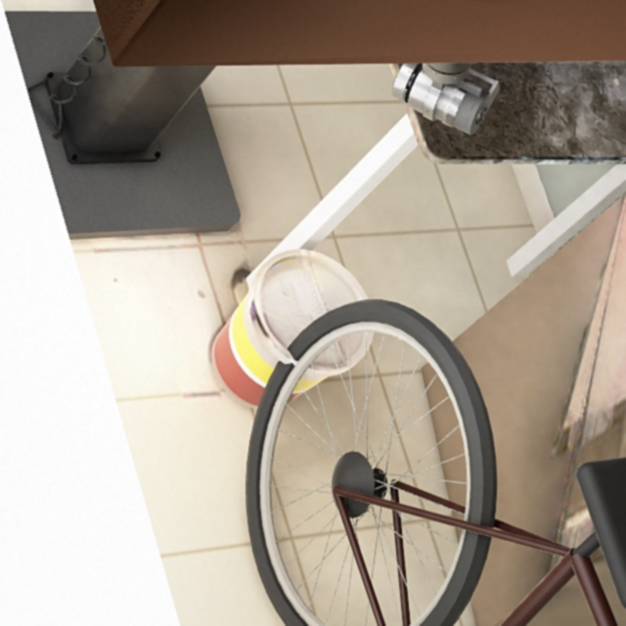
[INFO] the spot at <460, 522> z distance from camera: 13.0 ft.
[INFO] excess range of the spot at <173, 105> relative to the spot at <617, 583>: 2.8 ft.
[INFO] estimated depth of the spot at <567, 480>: 14.2 ft.
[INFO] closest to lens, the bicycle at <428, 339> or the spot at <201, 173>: The bicycle at <428, 339>.
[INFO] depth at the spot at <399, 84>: 12.5 ft.
